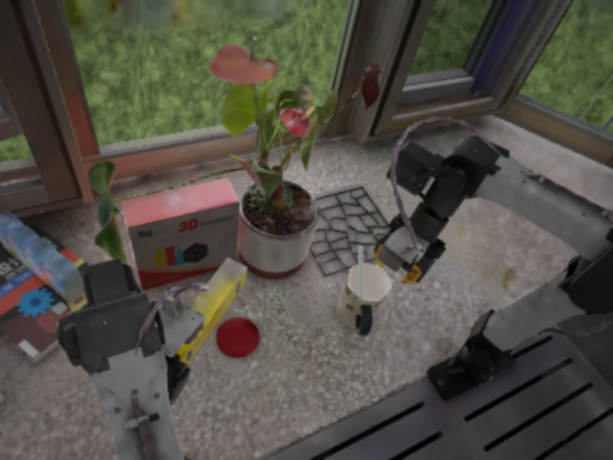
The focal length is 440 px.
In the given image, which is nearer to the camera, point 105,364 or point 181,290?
point 105,364

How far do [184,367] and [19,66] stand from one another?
0.556 metres

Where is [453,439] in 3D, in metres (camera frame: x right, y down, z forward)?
(0.276, 0.393, 0.834)

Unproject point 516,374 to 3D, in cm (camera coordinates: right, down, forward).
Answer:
(44.7, 30.7, 94.2)

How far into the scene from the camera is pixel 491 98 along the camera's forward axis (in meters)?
1.415

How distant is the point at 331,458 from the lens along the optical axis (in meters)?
0.779

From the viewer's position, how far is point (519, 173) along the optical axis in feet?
2.051

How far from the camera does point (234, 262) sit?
76.5 centimetres

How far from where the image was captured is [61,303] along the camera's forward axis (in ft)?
2.812

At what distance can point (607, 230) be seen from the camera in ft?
1.894

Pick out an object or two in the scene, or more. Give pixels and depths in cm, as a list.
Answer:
- light blue long box (58, 272): 79.8 cm
- cream mug (375, 288): 94.0 cm
- potted plant (277, 215): 91.1 cm
- red round coaster (241, 345): 88.0 cm

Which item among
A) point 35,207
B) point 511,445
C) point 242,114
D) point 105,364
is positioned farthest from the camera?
point 35,207

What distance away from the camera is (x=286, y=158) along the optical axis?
2.706 feet

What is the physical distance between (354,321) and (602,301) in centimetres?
44.4

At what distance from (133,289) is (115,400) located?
167 millimetres

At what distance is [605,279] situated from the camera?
0.593 metres

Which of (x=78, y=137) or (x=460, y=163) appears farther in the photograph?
(x=78, y=137)

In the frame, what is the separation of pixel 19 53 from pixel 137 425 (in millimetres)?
638
